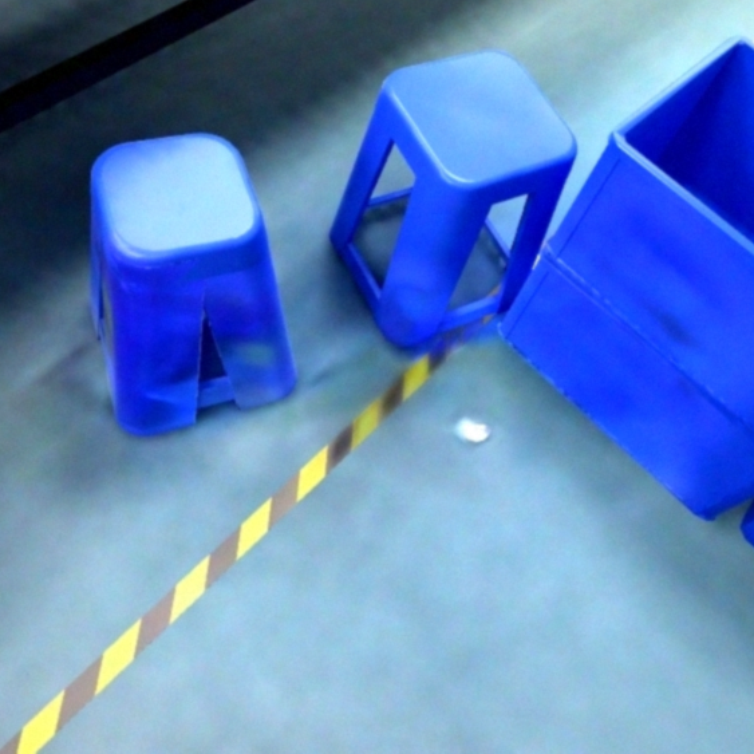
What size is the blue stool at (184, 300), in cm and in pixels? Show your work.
True size ≈ 48.2 cm
Edges: (150, 139), (207, 405)
Size in pixels = sqrt((207 - 150)^2 + (405 - 139)^2) = 272 px
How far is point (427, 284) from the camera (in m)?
1.411
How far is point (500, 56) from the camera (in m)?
1.372
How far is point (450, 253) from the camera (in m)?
1.348
